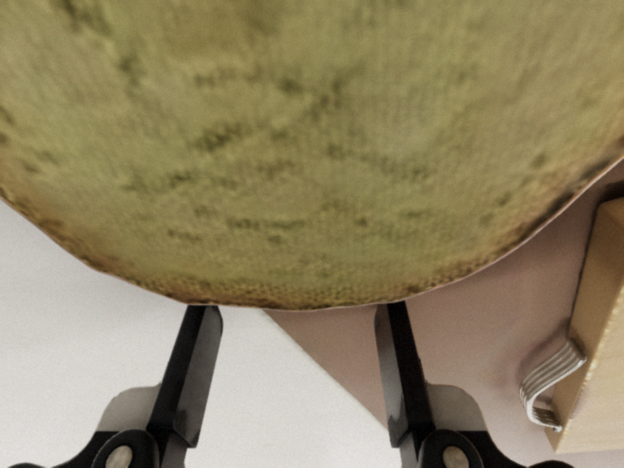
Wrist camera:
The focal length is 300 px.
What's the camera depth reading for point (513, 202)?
5.4 cm

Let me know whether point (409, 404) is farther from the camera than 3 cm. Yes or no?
yes

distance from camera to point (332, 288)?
7.1 cm

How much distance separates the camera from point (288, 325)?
12.2 cm

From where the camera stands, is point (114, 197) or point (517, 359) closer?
point (114, 197)

